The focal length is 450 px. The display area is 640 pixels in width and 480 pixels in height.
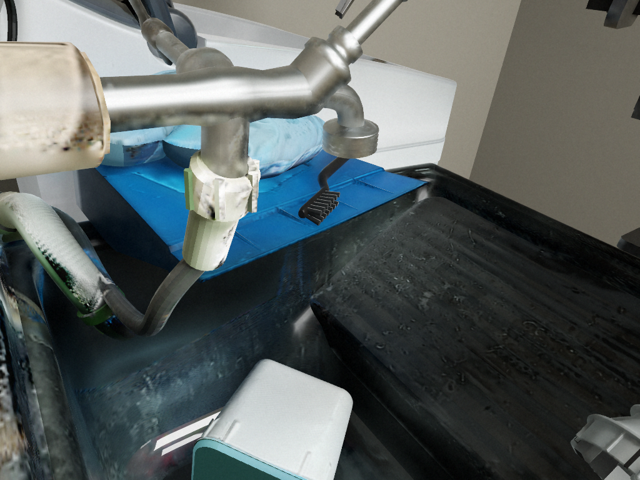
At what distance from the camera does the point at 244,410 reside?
1.366ft

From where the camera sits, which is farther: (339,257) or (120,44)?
(339,257)

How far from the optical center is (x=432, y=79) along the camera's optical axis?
0.73m

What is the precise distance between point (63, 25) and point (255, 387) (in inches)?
15.17

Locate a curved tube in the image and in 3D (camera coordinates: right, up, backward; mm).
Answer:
[55,244], at (-165, -3, -284)

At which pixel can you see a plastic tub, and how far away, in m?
(311, 408), 0.435 m

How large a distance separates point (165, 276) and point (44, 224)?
0.595 ft

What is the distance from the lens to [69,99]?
110mm

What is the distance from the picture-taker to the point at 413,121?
0.74 metres

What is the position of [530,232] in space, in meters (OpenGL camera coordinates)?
(0.260, 0.009, -0.558)

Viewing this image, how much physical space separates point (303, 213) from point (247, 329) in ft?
0.82

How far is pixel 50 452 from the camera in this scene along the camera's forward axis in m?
0.23

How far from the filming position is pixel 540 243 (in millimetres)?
550

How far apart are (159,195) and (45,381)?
14.6 cm

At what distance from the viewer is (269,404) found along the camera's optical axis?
0.43 metres

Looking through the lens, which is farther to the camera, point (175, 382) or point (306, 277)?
point (306, 277)

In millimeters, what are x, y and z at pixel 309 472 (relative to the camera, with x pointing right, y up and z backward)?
(-9, -194, -378)

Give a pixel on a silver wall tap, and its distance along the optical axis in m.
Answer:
(73, 134), 0.113 m

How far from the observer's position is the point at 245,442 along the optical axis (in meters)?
0.39

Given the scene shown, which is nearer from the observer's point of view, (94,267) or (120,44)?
(94,267)

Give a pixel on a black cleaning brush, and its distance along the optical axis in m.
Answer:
(313, 214), 0.338 m
